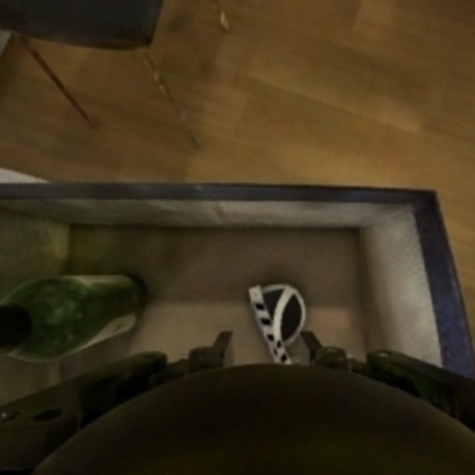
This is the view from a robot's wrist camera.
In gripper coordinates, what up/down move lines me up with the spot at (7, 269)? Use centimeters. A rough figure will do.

The up/down offset of the spot at (7, 269) from the tool axis, in the end effector's frame, is 4 cm up.

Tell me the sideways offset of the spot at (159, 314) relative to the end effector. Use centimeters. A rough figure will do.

The lateral offset of the spot at (159, 314) from the gripper fingertips is 9 cm left.

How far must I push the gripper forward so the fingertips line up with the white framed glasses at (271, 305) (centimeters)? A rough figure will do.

Along the tool axis, the white framed glasses at (271, 305) sits beyond the tool tip by 9 cm.

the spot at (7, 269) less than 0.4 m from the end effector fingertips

Yes.

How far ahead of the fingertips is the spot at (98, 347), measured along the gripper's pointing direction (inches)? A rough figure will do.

To be level with the spot at (98, 347), the gripper must still advance 4 in.

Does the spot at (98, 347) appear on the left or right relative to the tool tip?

To center on the spot at (98, 347), the arm must translate left.

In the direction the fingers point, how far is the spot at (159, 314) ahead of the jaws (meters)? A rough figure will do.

Measured along the approach axis, the fingertips are short of the spot at (159, 314) by 0.10 m.

